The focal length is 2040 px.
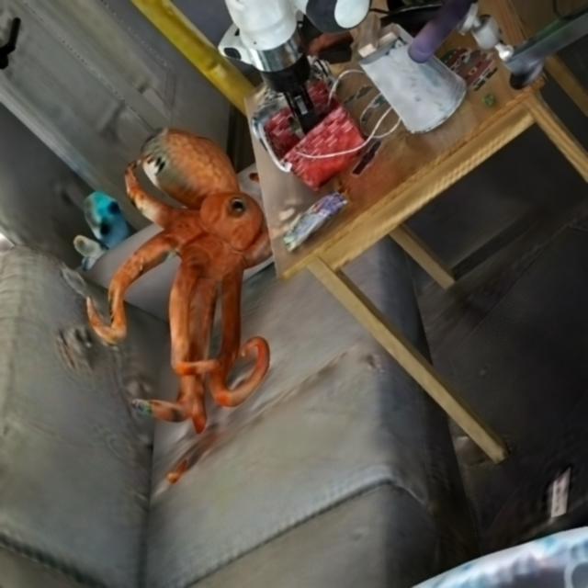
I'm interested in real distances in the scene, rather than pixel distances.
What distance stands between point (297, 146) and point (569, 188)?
77.7 cm

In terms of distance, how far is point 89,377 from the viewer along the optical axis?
13.512 feet

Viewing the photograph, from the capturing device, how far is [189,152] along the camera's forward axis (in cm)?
412.5

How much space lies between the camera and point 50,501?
3.78m

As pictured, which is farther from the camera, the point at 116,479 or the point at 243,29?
the point at 116,479

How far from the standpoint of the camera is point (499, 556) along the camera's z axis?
98.71 inches

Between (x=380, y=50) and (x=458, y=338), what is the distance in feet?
2.56

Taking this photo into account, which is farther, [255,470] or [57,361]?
[57,361]

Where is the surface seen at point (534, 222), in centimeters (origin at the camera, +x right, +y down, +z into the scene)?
(43.8, -13.0, 371.9)

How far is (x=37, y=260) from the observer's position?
4.27m

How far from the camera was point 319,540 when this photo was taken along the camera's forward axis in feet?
11.47

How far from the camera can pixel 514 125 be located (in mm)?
3033

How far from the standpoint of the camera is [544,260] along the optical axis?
361.9cm

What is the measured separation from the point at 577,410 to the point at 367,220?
493mm

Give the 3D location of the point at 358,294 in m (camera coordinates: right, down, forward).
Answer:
(0.101, 0.001, 3.173)

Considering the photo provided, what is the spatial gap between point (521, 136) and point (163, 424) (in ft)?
3.04

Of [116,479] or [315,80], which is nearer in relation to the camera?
[315,80]
